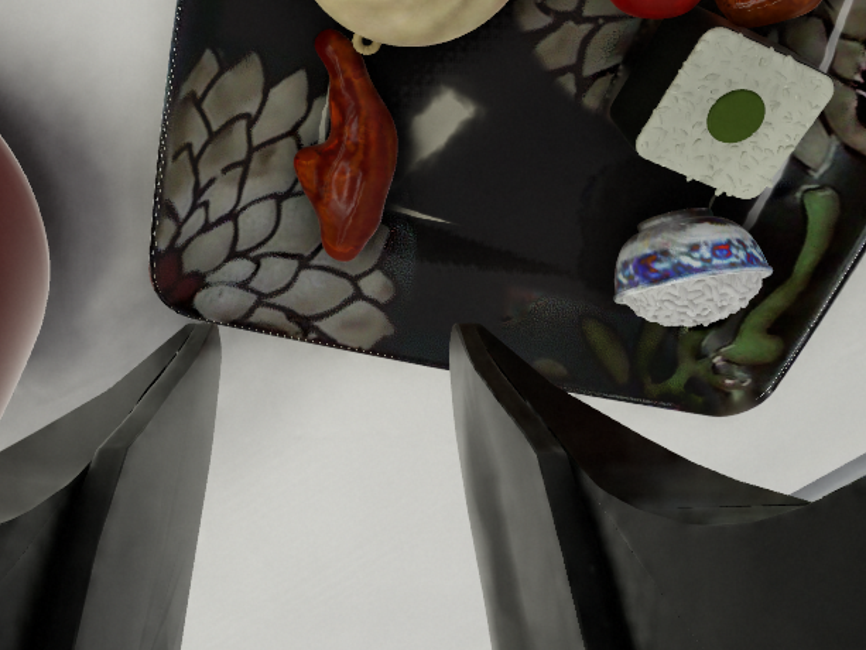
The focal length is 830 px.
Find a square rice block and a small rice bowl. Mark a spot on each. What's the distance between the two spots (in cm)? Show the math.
Square rice block: pixel (745, 113), depth ≈ 20.8 cm
Small rice bowl: pixel (663, 274), depth ≈ 22.3 cm
Offset in the image plane ≈ 4.5 cm
Depth offset = 22.3 - 20.8 = 1.5 cm
Total distance = √(offset in the image plane² + depth offset²) = √(4.5² + 1.5²) = 4.7 cm
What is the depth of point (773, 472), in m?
0.314
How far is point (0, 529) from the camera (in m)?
0.065
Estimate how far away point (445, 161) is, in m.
0.239
